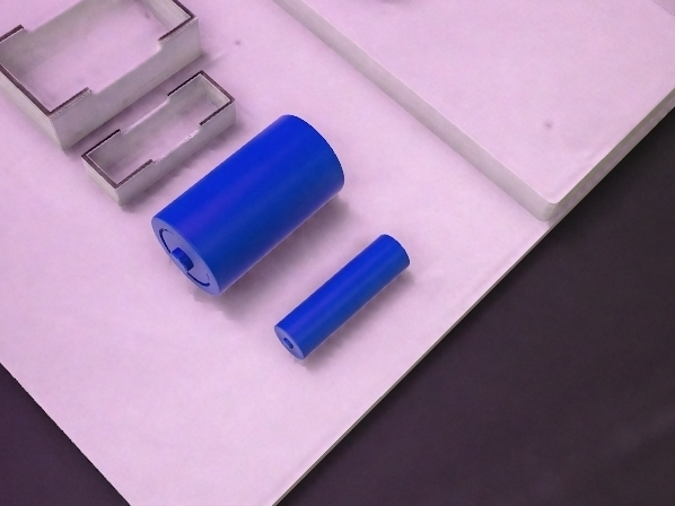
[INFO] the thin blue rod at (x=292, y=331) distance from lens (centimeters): 27.4
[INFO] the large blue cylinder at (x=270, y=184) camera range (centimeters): 27.8
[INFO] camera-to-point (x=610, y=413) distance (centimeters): 29.1
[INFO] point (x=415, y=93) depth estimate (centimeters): 32.1
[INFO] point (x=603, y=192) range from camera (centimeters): 33.1
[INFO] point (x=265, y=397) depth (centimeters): 27.9
